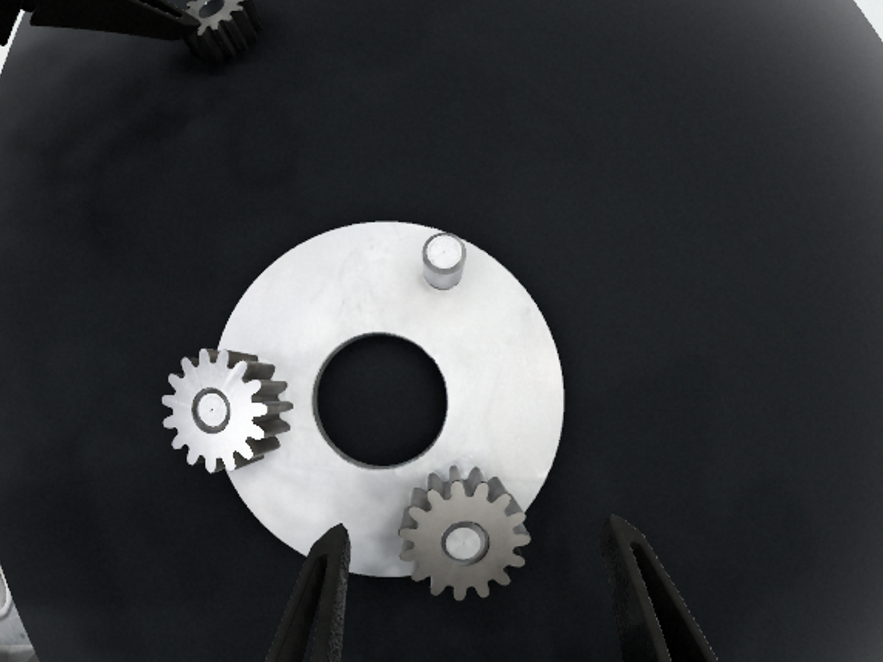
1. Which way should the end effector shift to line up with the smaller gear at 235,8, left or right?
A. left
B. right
A.
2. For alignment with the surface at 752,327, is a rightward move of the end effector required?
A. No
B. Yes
B.
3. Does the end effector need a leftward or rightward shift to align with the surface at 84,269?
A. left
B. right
A.
